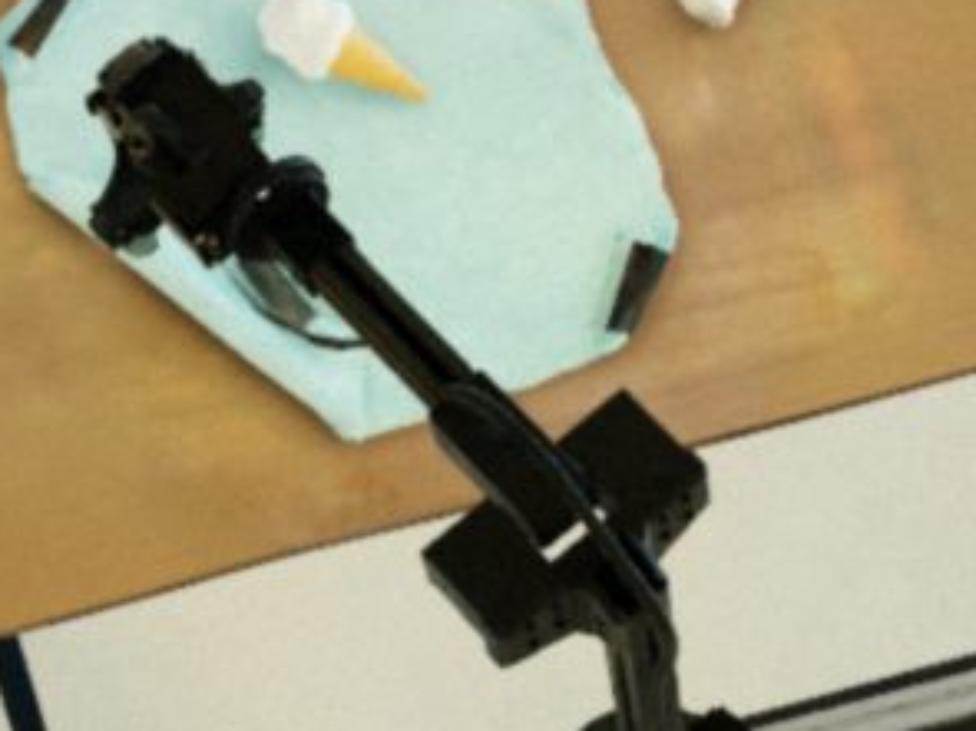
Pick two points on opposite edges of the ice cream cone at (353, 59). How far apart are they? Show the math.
Physical span ≈ 8.5 cm
Endpoints: (268, 0), (405, 95)
Span in the image = sqrt((405 - 268)^2 + (95 - 0)^2) = 167 px
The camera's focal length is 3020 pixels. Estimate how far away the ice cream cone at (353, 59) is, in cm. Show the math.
Distance = focal length * physical span / span in the image = 3020 * 8.5 / 167 = 153.7 cm
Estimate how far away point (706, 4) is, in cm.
153.3
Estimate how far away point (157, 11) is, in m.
1.547
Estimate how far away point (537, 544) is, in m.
1.144
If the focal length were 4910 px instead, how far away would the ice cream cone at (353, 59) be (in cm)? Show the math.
Distance = focal length * physical span / span in the image = 4910 * 8.5 / 167 = 249.9 cm
